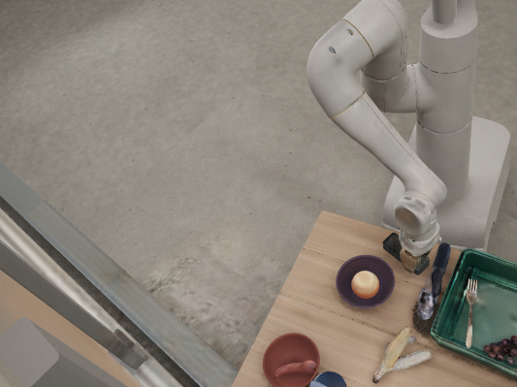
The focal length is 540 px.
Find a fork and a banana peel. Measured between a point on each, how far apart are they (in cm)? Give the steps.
Fork: pixel (469, 298), depth ≈ 140.2 cm
Banana peel: pixel (394, 358), depth ≈ 131.9 cm
Offset across the image ≈ 24.9 cm
Depth offset = 140.2 - 131.9 = 8.3 cm
Total distance = sqrt(offset across the image^2 + depth offset^2) = sqrt(24.9^2 + 8.3^2) = 26.2 cm
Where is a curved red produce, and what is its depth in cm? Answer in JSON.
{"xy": [290, 368], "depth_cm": 135.5}
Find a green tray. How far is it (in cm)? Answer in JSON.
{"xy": [509, 310], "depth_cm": 137.0}
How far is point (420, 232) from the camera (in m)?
1.183
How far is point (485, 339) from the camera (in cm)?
133.7
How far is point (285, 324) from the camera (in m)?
1.457
